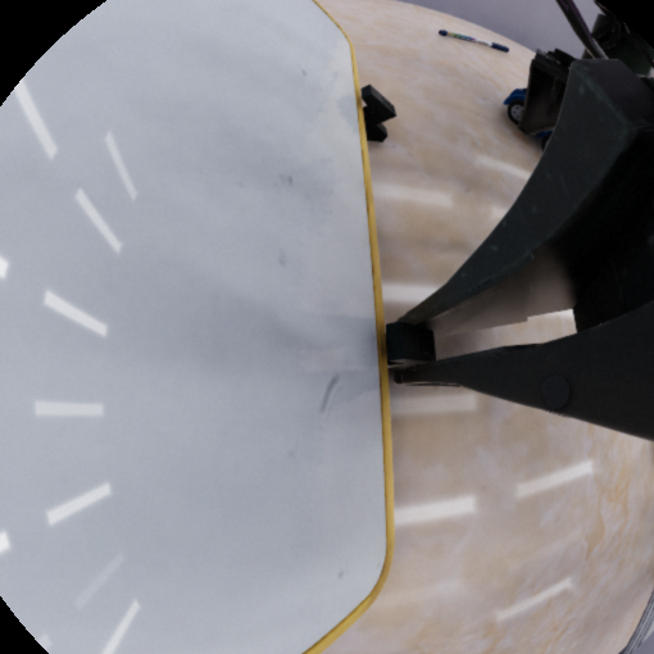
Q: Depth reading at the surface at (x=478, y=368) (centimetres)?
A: 7.3 centimetres
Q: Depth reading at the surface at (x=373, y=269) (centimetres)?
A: 11.1 centimetres
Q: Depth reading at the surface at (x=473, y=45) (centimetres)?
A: 25.3 centimetres
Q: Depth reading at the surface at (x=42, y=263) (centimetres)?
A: 2.9 centimetres
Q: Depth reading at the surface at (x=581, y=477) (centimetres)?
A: 12.6 centimetres
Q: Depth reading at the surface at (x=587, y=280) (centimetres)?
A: 6.6 centimetres
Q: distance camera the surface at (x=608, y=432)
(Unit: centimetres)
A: 13.5 centimetres
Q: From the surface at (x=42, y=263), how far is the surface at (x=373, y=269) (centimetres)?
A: 10.2 centimetres
